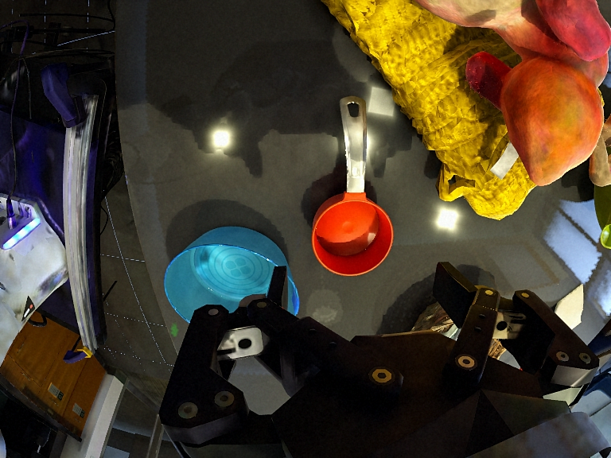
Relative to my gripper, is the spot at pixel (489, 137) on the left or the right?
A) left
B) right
B
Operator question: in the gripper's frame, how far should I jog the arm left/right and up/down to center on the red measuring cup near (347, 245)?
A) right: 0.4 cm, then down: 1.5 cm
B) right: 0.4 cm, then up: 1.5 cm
A
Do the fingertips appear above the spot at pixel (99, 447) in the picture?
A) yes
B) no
A
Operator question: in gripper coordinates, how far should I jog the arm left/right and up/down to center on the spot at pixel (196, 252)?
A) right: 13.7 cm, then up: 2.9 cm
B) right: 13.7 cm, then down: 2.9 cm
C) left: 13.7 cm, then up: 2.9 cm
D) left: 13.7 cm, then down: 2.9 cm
D
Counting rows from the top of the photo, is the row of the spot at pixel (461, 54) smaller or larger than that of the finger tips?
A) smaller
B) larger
A
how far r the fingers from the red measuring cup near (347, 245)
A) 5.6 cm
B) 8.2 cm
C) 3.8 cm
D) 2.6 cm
B
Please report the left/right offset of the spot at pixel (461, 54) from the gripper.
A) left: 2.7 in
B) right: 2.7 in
B
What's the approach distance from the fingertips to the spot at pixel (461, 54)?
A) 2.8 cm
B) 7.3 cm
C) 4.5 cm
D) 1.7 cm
D
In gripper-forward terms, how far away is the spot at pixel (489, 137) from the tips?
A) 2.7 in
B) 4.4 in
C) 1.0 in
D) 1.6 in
C
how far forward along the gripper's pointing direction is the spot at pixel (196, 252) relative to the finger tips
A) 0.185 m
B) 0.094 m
B
